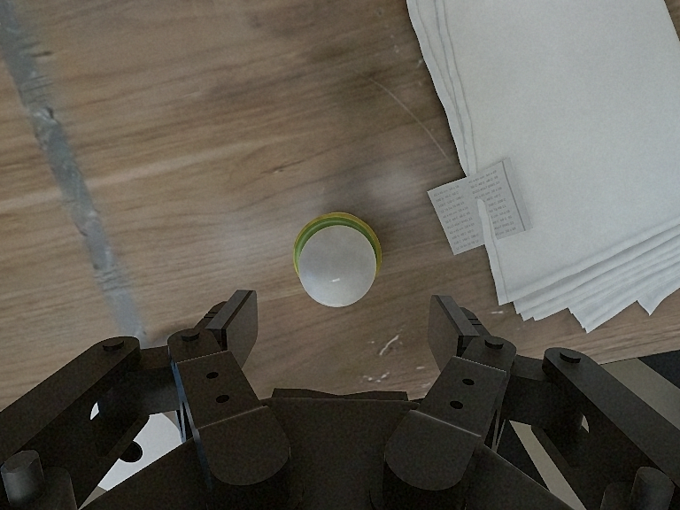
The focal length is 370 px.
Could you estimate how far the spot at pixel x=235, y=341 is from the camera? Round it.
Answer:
The depth at the spot at pixel x=235, y=341 is 5 in.
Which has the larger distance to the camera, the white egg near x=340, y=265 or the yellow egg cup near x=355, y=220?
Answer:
Of the white egg near x=340, y=265 and the yellow egg cup near x=355, y=220, the one farther from the camera is the yellow egg cup.
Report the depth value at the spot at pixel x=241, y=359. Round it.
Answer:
The distance between the lens and the spot at pixel x=241, y=359 is 5 in.
